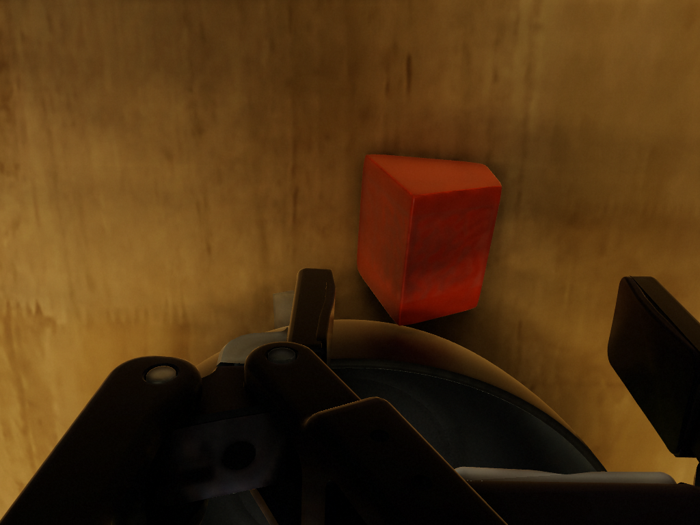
Query: Out of the red block at x=453, y=229 and the spot at x=505, y=279, which is closer in?
Result: the red block at x=453, y=229
Query: what is distance of the spot at x=658, y=32 to the camera
In cm, please.
Result: around 21.3 centimeters
Query: Q: distance between the spot at x=505, y=279 and the red block at x=453, y=229, in cm?
Result: around 5.0 centimeters
Query: distance camera the spot at x=195, y=191
In cm, please.
Result: around 22.9 centimeters
Query: Determine whether the spot at x=310, y=473 is positioned farther from the camera than the spot at x=532, y=108. Answer yes or no.
Result: no
Query: Can you tell if the spot at x=457, y=434 is more than 20 centimeters away from the camera? Answer yes or no.
Result: yes
Query: Estimate depth: the spot at x=368, y=125. In cm, please.
Result: around 22.2 centimeters
